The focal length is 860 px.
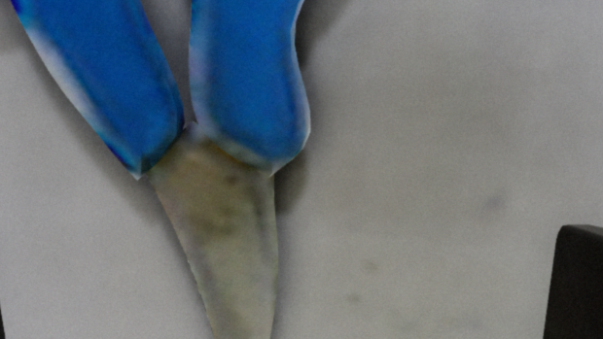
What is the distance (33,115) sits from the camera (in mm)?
125

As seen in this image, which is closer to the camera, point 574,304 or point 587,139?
point 574,304

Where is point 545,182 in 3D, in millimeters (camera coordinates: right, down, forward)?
(36, 2, 126)

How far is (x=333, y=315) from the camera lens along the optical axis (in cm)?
13.7

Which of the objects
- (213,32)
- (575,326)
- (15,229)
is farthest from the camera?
(15,229)

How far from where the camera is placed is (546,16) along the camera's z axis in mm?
116

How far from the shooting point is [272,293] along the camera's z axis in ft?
0.428

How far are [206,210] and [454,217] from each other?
0.122 ft

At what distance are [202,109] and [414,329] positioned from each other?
5.1 cm

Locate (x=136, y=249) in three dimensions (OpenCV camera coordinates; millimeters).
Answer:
(-26, 12, 134)

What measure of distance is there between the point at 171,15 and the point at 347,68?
0.025m

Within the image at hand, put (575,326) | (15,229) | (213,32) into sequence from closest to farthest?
(575,326)
(213,32)
(15,229)

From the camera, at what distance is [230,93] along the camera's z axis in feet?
0.373

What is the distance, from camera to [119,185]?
12.9 cm

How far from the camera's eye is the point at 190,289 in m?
0.136

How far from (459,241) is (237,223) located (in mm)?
34

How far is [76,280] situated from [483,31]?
7.3cm

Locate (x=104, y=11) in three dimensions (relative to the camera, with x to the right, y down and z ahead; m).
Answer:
(-0.025, -0.020, 0.110)

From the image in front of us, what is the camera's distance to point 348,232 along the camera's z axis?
5.15 inches

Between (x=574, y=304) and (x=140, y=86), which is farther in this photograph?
(x=140, y=86)

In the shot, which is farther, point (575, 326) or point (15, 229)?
point (15, 229)

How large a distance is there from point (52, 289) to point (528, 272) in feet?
0.247

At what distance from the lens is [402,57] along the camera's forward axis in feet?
0.392
